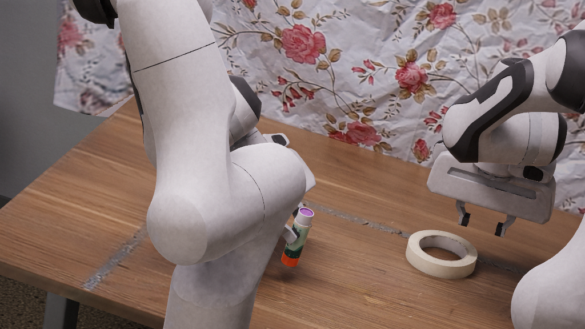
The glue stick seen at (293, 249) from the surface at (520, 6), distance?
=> About 0.6 metres.
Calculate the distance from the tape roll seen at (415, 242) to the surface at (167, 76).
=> About 0.8 metres.
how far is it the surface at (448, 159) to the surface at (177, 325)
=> About 0.7 metres.
